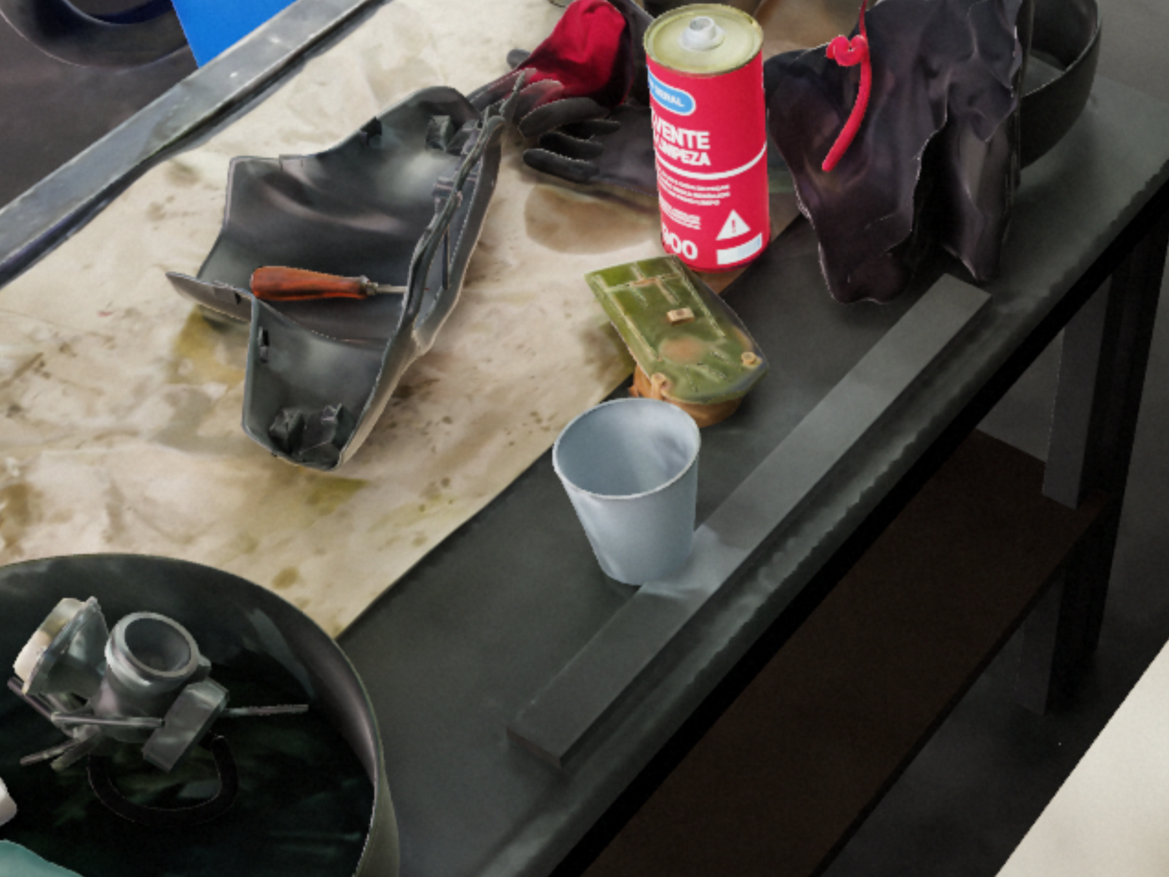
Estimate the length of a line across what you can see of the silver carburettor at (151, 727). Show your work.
Physical size: about 14.9 cm
Edges: (25, 646), (238, 783)
Size in pixels = sqrt((238 - 25)^2 + (783 - 646)^2) = 253 px
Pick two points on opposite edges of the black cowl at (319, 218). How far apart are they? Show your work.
Physical size: about 21.1 cm
Edges: (227, 167), (458, 297)
Size in pixels = sqrt((458 - 227)^2 + (297 - 167)^2) = 265 px
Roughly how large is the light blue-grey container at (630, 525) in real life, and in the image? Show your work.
Physical size: about 12.0 cm
Edges: (604, 401), (680, 564)
Size in pixels = sqrt((680 - 604)^2 + (564 - 401)^2) = 180 px
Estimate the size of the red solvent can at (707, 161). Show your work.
Physical size: about 20.4 cm
Edges: (702, 3), (712, 273)
Size in pixels = sqrt((712 - 702)^2 + (273 - 3)^2) = 270 px
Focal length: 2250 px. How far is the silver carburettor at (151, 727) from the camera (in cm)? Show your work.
Distance from the camera = focal length * physical size / size in pixels = 2250 * 14.9 / 253 = 132.5 cm
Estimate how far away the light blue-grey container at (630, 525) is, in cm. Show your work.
Distance from the camera = focal length * physical size / size in pixels = 2250 * 12.0 / 180 = 150.0 cm
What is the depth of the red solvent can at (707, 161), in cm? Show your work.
Distance from the camera = focal length * physical size / size in pixels = 2250 * 20.4 / 270 = 170.0 cm
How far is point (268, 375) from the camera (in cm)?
157.2
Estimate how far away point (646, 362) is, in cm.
161.0
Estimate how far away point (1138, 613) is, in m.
2.549
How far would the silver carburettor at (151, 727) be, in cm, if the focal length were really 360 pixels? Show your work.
Distance from the camera = focal length * physical size / size in pixels = 360 * 14.9 / 253 = 21.2 cm
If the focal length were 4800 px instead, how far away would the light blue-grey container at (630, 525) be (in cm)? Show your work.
Distance from the camera = focal length * physical size / size in pixels = 4800 * 12.0 / 180 = 320.0 cm
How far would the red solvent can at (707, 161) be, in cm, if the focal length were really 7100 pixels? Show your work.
Distance from the camera = focal length * physical size / size in pixels = 7100 * 20.4 / 270 = 536.4 cm
